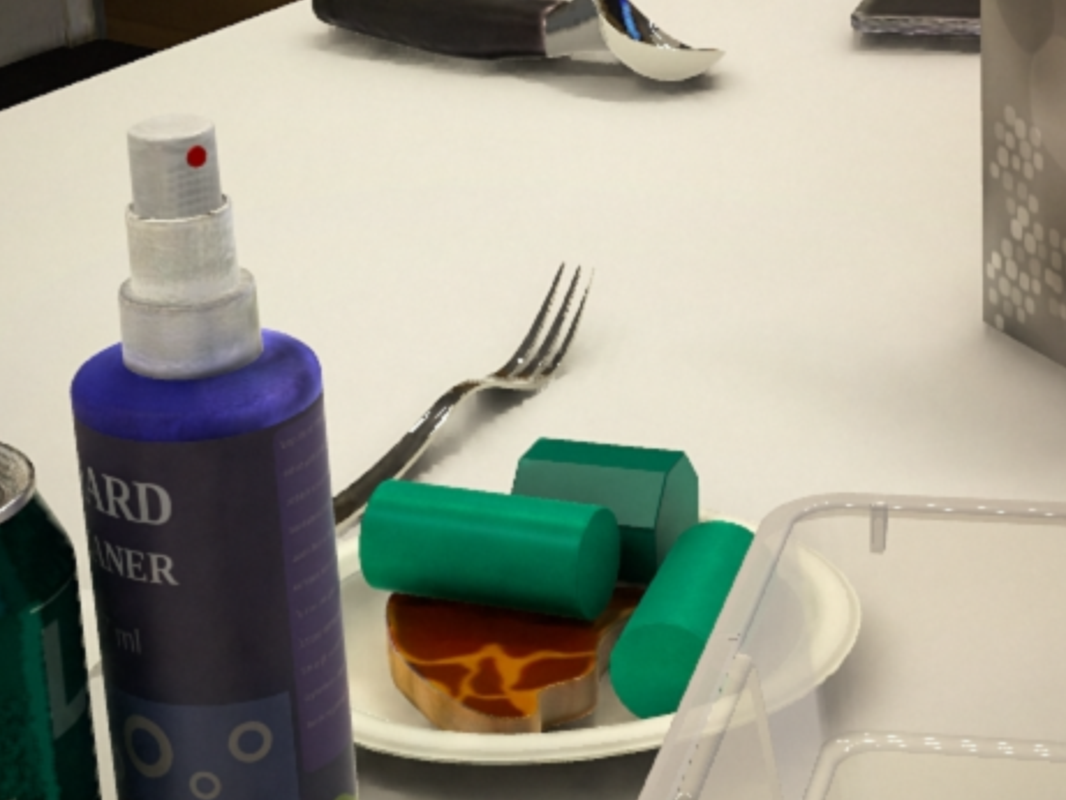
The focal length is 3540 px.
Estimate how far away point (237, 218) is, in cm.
122.2
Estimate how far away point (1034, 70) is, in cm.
103.1
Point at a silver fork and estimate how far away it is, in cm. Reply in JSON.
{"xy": [426, 433], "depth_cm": 101.0}
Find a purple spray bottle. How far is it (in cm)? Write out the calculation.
Location: (239, 549)
Endpoints: (101, 661), (344, 640)
Size in pixels = sqrt((344 - 101)^2 + (661 - 640)^2) = 244 px
True size: about 4.9 cm
Distance from the camera = focal length * true size / size in pixels = 3540 * 4.9 / 244 = 71.1 cm
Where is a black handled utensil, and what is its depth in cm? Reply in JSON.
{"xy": [477, 24], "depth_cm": 136.2}
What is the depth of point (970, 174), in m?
1.222
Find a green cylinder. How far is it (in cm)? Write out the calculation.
Location: (498, 558)
Endpoints: (360, 529), (619, 566)
Size in pixels = sqrt((619 - 360)^2 + (566 - 529)^2) = 262 px
True size: about 6.5 cm
Distance from the camera = focal length * true size / size in pixels = 3540 * 6.5 / 262 = 87.8 cm
